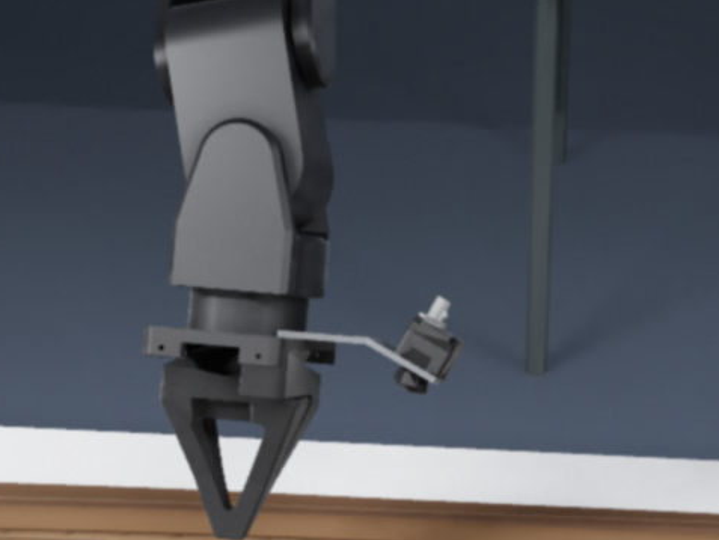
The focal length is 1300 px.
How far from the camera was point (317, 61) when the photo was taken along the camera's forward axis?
64.0 cm

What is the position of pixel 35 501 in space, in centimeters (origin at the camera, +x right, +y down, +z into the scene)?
(-17.9, 13.1, 76.9)

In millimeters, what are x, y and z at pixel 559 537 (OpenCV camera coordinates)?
(110, 148, 706)

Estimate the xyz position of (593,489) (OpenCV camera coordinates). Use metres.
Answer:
(0.138, 0.131, 0.760)

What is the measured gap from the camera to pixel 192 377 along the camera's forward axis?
0.640m

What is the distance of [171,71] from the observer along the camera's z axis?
64.4cm

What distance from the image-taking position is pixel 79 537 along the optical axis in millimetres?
740

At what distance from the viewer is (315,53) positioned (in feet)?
2.096

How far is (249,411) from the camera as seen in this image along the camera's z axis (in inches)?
25.22

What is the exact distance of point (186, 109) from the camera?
2.103ft

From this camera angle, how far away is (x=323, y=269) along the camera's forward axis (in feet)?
2.128

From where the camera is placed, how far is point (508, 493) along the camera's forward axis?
0.761m
